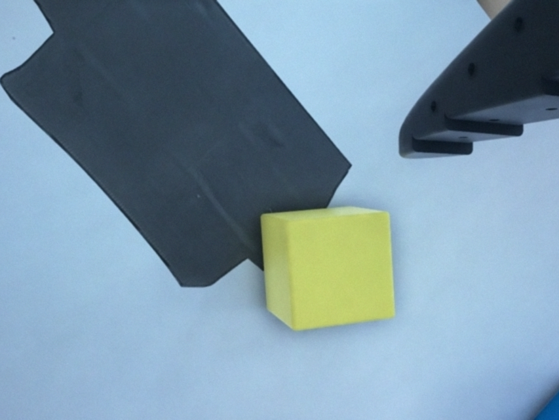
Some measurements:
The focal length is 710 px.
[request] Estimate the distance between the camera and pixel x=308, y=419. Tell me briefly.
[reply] Approximately 186 millimetres.
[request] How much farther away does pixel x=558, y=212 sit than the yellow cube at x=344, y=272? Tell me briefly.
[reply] 43 millimetres farther.
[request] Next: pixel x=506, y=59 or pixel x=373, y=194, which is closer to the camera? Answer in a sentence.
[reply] Pixel x=506, y=59 is in front.
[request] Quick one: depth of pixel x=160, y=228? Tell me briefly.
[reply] Roughly 172 millimetres from the viewpoint.
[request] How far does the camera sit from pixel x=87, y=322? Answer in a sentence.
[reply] I'd say 169 millimetres.
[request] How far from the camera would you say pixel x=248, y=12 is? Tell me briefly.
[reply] Somewhere near 175 millimetres.
